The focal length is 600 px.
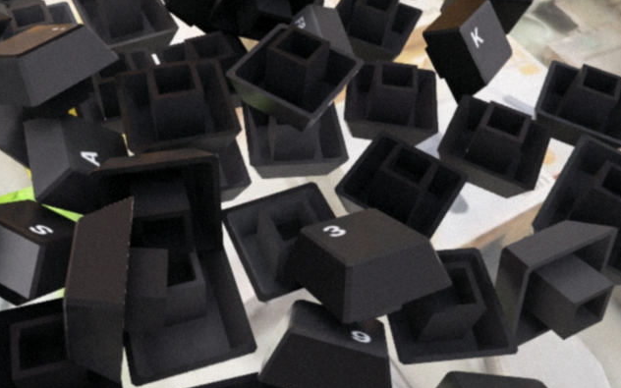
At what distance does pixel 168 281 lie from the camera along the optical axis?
0.090 metres

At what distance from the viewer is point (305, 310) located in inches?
3.41

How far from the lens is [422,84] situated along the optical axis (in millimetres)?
127

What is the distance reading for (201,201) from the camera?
0.305 ft

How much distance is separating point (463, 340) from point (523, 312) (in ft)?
0.040

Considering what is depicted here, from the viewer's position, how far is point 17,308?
0.084m

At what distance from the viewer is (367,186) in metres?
0.113

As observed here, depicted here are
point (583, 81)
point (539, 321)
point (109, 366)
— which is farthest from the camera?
point (583, 81)

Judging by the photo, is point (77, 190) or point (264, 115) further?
point (264, 115)

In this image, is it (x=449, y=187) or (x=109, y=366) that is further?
(x=449, y=187)

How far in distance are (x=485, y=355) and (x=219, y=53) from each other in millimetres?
74

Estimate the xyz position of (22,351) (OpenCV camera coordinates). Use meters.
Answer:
(-0.038, 0.021, 0.078)

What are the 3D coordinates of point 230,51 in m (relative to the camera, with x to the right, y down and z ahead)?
(-0.016, -0.028, 0.115)

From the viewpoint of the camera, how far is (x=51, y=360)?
81 millimetres

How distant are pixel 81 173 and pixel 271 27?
0.052m

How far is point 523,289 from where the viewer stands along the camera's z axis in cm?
9.0

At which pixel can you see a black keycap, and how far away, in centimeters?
(168,117), 9.3 centimeters
